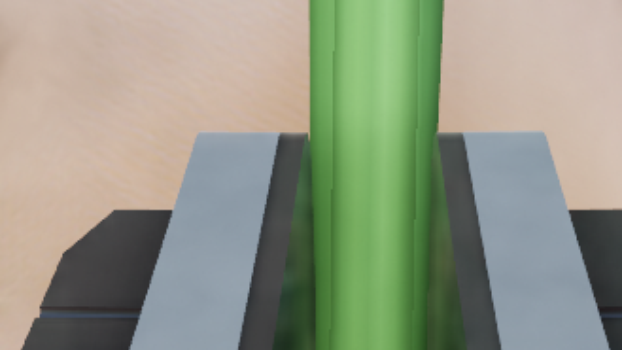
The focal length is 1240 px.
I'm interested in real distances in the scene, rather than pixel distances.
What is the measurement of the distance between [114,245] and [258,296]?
0.01 meters

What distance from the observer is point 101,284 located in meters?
0.07

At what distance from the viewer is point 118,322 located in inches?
2.61

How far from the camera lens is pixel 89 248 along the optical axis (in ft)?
0.24

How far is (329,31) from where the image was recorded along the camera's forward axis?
0.270ft

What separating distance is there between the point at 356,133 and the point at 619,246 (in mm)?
19

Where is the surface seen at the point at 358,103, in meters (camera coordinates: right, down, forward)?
(0.003, -0.005, 0.081)

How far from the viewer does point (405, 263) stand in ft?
0.27

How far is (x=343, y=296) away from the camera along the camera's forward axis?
8.4 cm

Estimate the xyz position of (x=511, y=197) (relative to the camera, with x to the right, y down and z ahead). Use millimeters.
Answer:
(11, 1, 69)

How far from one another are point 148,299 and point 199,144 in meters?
0.02

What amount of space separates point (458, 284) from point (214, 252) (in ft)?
0.04

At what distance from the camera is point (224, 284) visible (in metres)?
0.06

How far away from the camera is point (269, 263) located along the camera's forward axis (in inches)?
2.51

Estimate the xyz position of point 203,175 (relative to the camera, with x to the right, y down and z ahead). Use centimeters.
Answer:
(-0.6, 0.0, 7.2)

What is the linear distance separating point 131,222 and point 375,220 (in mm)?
16

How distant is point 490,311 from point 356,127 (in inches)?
0.97

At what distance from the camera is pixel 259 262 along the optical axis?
6.4 cm
